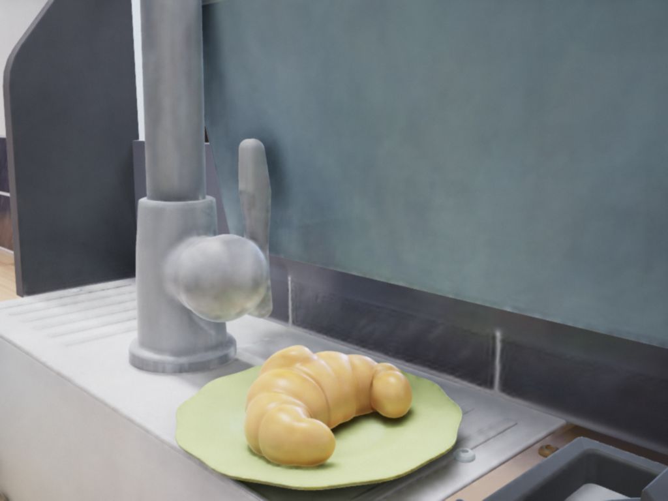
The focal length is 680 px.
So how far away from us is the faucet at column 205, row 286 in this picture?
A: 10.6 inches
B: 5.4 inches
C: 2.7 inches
A: 10.6 inches
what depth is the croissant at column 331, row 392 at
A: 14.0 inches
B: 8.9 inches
B: 8.9 inches
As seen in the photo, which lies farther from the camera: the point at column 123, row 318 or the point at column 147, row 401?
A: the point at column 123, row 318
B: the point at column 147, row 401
A: the point at column 123, row 318
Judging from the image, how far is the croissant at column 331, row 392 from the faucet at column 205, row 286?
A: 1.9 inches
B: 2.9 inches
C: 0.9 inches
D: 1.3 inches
B: 2.9 inches
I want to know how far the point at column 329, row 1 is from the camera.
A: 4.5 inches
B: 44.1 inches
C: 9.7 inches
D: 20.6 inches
C: 9.7 inches
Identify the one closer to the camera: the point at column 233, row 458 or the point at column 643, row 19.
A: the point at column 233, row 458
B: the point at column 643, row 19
B: the point at column 643, row 19
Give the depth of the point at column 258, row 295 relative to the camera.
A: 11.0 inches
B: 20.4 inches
A: 11.0 inches
